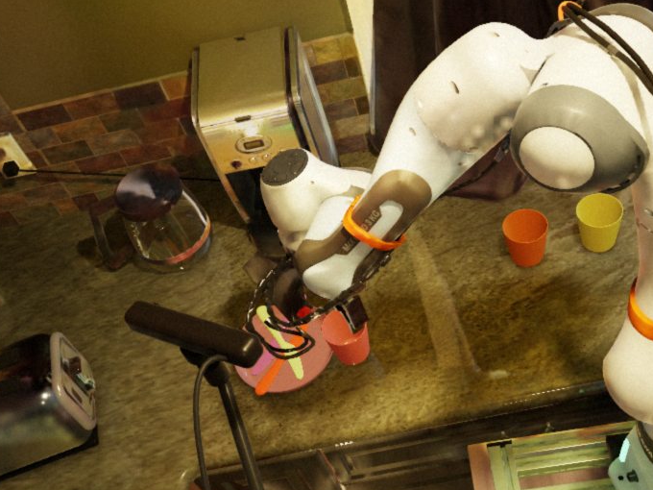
Taking depth into account, the yellow plastic cup at (608, 209) and the glass carafe at (162, 238) are 2.7 feet apart.
The orange plastic cup at (519, 229) appears at a camera distance of 4.7 feet.
The distance from the carafe lid at (154, 183) to the spot at pixel (294, 323) is 2.1 feet.
